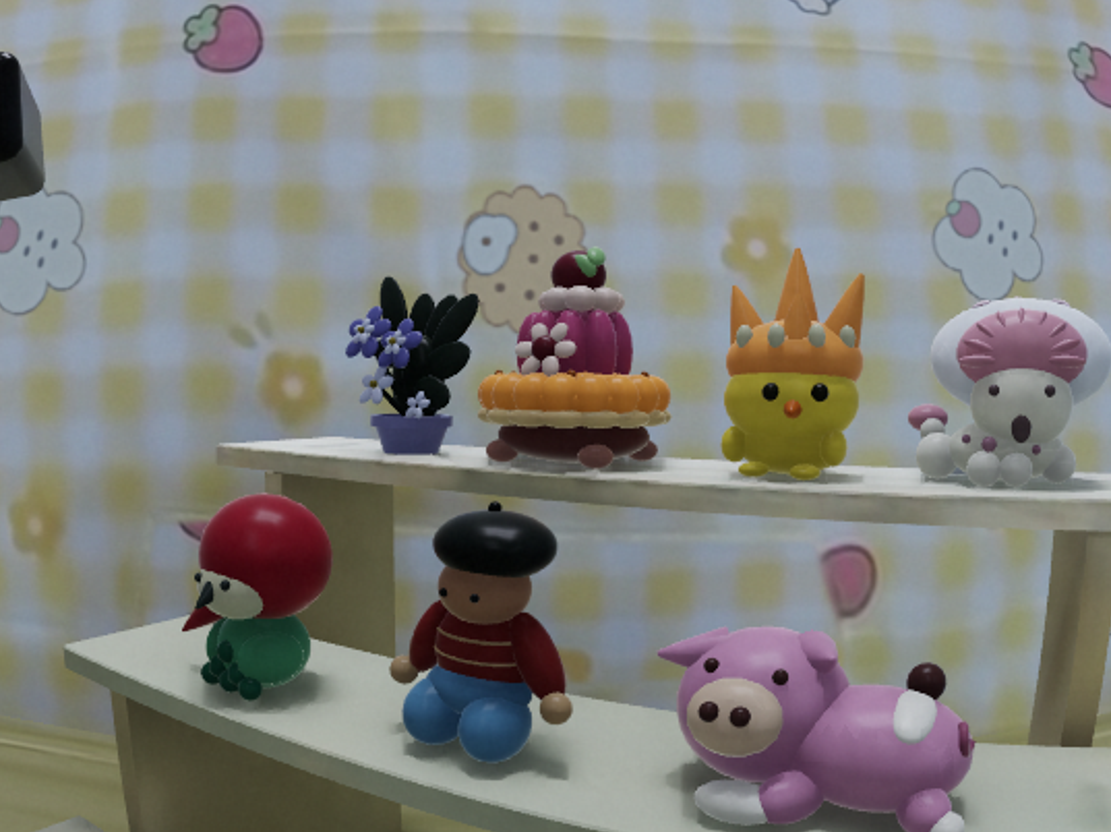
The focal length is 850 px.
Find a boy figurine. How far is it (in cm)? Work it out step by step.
Location: (485, 644)
Opposite edges: (465, 513), (487, 761)
Apparent span = √((487 - 465)² + (761 - 513)²) = 249 px
Actual span ≈ 5.2 cm
Depth = focal length · actual span / apparent span = 850 · 5.2 / 249 = 17.8 cm
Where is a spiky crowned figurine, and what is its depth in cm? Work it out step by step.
Location: (766, 398)
Opposite edges: (726, 359), (862, 369)
Apparent span = √((862 - 726)² + (369 - 359)²) = 136 px
Actual span ≈ 3.6 cm
Depth = focal length · actual span / apparent span = 850 · 3.6 / 136 = 22.5 cm
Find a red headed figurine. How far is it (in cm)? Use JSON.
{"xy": [274, 559], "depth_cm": 19.3}
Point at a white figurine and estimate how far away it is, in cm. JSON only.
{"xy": [1021, 408], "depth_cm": 17.8}
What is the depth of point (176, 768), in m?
0.220
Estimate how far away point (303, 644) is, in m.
0.204
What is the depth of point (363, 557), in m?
0.303
